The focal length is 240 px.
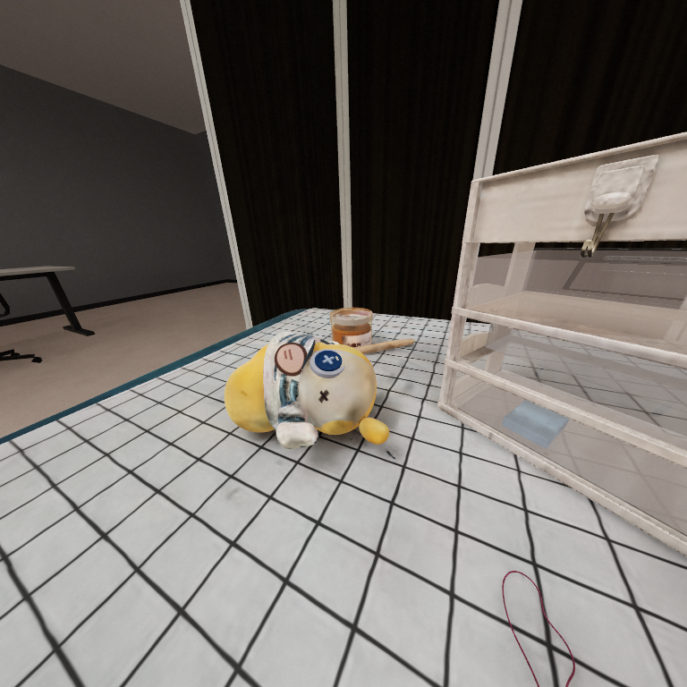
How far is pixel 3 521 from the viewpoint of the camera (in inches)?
7.74

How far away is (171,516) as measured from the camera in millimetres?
195

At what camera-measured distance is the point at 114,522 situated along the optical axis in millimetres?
192

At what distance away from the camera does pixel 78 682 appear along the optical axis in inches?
4.80

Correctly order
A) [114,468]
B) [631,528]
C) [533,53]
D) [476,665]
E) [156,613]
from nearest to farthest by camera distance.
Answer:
[476,665], [156,613], [631,528], [114,468], [533,53]

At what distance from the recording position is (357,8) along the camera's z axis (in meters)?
0.854

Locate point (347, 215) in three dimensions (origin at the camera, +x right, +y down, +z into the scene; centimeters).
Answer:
(1.9, -59.8, 113.0)

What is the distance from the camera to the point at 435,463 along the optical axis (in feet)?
0.760

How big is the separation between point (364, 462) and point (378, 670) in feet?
0.408

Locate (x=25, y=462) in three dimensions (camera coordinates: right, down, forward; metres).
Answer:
(-0.328, 0.123, 0.250)

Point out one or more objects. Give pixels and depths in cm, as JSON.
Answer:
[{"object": "yellow plush toy", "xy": [325, 399], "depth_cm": 22.5}]

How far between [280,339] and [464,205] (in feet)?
2.967

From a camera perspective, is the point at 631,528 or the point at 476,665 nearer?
the point at 476,665

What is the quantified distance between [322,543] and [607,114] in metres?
1.106

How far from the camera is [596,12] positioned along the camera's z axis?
1.915ft

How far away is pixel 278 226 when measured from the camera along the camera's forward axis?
880mm

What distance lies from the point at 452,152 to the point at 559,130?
281 millimetres

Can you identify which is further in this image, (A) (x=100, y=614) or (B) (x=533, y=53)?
(B) (x=533, y=53)
